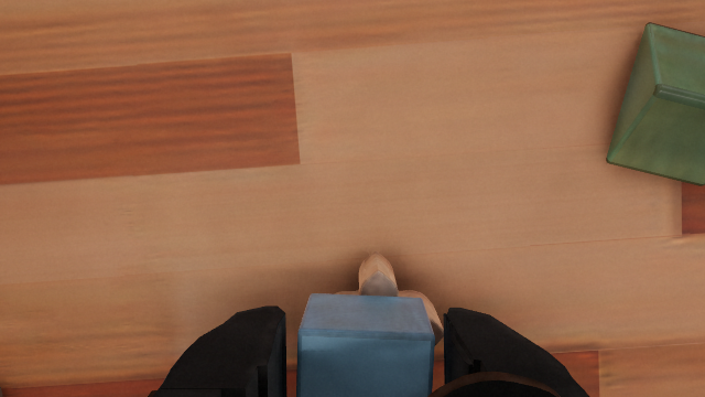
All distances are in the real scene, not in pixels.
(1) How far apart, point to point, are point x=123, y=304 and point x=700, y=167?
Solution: About 17 cm.
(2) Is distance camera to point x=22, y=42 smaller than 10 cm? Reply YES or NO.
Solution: NO
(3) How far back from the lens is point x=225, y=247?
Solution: It's about 18 cm away.
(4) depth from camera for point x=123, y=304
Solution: Roughly 18 cm.
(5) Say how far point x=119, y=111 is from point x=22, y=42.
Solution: The distance is about 3 cm.
